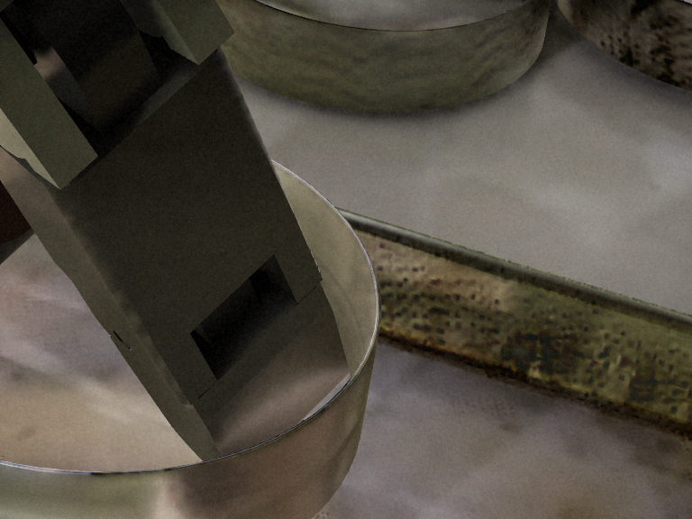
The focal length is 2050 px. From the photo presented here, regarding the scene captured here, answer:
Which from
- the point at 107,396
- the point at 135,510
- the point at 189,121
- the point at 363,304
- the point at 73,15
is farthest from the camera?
the point at 107,396

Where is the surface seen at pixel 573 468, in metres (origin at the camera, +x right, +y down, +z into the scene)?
(0.054, 0.049, 0.486)

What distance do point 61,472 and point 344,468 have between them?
0.240 feet

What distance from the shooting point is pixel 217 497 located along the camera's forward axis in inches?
15.64

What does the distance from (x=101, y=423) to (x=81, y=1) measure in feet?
0.67

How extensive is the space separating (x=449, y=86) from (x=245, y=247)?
0.28 meters

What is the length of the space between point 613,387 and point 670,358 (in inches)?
0.65

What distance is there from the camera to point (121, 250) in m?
0.33

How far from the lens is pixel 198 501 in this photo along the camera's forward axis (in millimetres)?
395

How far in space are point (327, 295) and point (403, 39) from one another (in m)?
0.15

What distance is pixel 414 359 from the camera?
20.19 inches

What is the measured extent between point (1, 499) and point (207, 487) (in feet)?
0.13

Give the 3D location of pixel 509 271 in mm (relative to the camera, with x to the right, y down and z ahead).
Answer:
(40, 3, 506)

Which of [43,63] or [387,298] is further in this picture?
[387,298]

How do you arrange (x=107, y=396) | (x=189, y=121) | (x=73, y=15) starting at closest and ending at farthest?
(x=73, y=15)
(x=189, y=121)
(x=107, y=396)

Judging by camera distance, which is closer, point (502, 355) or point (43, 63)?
point (43, 63)

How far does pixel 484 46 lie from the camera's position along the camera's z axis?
2.034 feet

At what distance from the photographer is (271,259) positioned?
1.206 ft

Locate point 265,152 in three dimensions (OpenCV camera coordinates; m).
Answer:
(-0.013, -0.018, 0.342)

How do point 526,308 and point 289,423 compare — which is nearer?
point 289,423

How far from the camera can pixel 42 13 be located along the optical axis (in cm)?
29.3

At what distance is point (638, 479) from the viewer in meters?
0.48

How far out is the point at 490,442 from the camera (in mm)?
490
